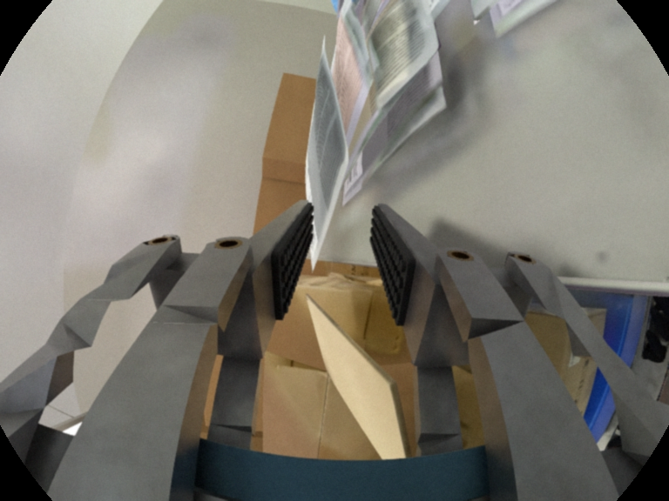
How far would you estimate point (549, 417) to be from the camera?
1.3cm

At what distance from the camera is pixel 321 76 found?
6.28 inches

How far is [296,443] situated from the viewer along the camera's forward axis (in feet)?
1.118

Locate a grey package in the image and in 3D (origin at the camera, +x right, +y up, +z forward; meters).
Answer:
(322,140), at (-0.008, 0.073, 0.163)

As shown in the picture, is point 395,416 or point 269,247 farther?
point 395,416

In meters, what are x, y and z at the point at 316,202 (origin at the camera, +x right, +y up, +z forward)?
(-0.014, 0.038, 0.204)

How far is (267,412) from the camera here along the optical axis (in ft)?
1.218

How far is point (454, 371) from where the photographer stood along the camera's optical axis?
335 mm

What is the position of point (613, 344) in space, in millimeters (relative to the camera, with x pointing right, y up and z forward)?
(456, -154, 225)

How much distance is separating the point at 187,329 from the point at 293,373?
1.229ft

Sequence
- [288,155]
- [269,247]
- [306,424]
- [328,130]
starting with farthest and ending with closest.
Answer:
[288,155] > [306,424] > [328,130] > [269,247]

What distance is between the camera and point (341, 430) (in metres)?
0.330

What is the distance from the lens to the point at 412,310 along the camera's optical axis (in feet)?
0.200

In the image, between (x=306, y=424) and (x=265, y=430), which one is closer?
(x=306, y=424)

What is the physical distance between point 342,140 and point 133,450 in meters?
0.133

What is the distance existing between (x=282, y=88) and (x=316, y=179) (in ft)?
4.364

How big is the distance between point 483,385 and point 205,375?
2.8 centimetres

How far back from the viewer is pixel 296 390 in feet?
1.141
